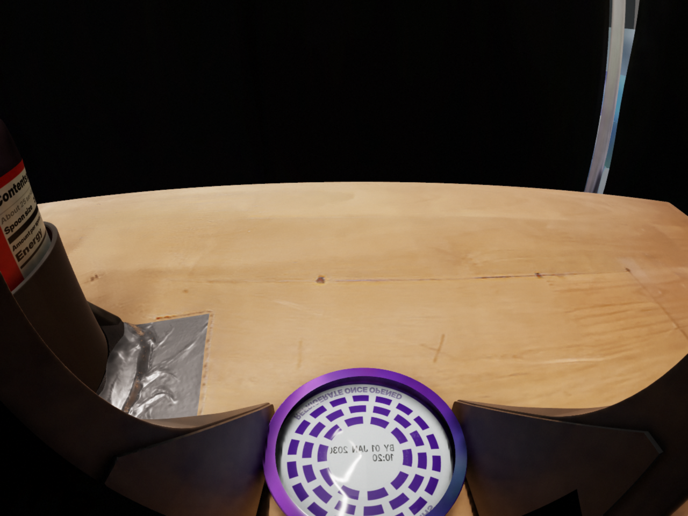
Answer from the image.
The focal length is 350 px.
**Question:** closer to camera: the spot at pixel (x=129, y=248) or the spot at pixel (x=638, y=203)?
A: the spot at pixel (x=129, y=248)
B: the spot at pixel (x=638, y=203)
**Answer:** A

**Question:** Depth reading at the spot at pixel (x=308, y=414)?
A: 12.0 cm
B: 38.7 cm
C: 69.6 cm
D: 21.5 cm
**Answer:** A

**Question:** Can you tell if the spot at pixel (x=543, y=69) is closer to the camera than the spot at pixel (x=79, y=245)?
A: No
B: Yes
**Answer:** A

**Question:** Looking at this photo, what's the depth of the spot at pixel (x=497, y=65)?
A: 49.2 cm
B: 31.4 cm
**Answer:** A

